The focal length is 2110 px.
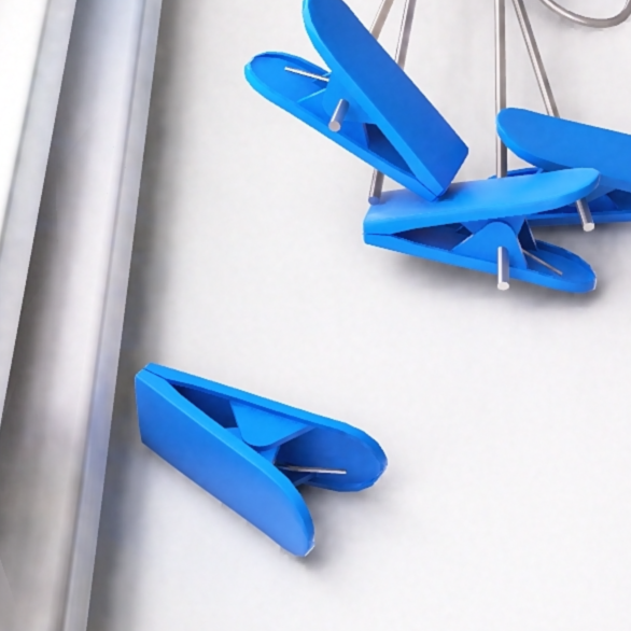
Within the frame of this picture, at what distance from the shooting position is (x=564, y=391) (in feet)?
1.60

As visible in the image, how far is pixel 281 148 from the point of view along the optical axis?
56.6 cm

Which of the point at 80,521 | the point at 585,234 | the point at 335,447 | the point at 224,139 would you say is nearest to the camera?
the point at 80,521

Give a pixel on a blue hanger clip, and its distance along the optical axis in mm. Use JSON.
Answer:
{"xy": [485, 210], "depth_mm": 501}

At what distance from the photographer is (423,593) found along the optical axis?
44.2 cm

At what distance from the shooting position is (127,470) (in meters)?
0.47

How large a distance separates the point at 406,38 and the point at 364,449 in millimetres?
152

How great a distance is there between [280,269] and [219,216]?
0.03m

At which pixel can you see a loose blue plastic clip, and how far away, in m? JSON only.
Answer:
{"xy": [262, 434], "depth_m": 0.454}

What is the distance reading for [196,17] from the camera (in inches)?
24.32

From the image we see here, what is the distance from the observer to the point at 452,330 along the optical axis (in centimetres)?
50.7

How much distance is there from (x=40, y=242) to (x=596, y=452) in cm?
13.7

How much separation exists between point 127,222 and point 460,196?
82 mm

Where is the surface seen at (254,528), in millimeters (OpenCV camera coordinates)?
(-13, 46, 459)

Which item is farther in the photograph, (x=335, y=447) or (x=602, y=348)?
(x=602, y=348)

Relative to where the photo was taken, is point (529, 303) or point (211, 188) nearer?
point (529, 303)

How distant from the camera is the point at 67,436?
44.2cm

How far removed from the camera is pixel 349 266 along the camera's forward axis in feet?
1.73

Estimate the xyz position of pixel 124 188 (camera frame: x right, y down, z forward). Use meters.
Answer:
(-0.047, -0.031, 0.516)
